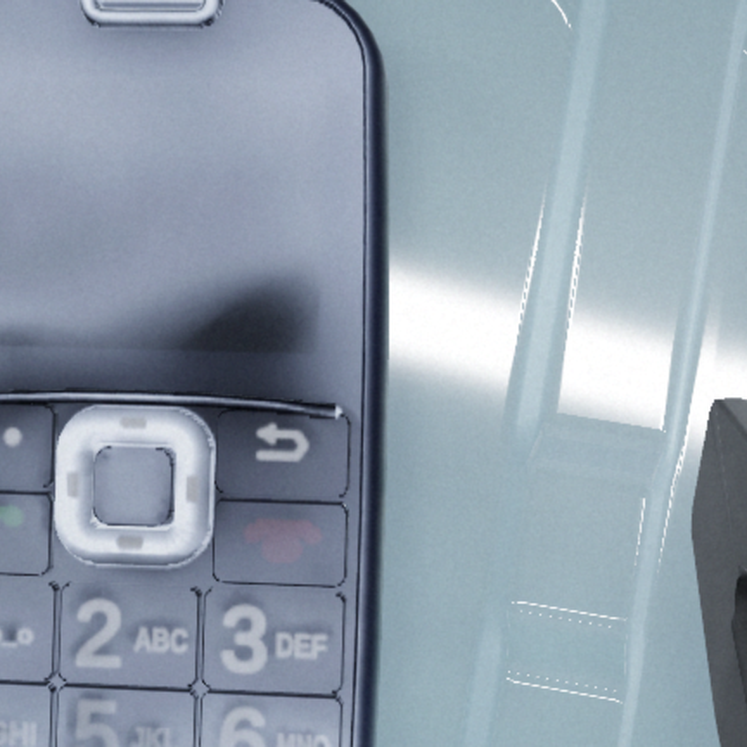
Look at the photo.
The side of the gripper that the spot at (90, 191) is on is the left.
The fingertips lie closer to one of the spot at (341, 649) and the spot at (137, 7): the spot at (341, 649).
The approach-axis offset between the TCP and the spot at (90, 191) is 48 millimeters.
